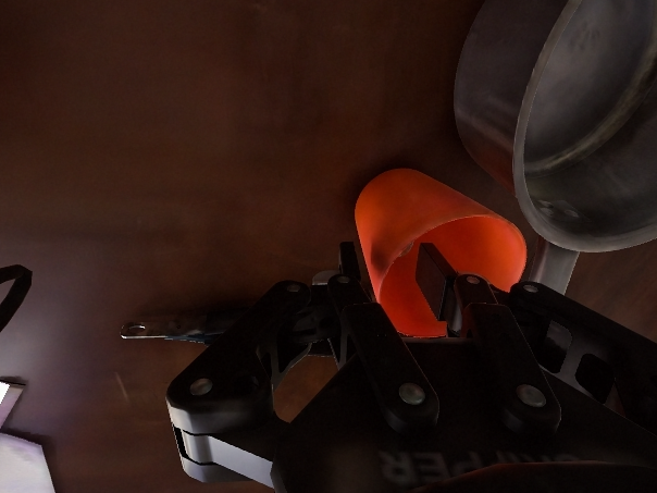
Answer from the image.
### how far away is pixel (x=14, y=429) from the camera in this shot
~0.288 m

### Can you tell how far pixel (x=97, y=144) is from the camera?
~0.179 m

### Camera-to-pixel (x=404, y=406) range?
~0.071 m

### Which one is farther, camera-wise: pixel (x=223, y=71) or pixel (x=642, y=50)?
pixel (x=642, y=50)

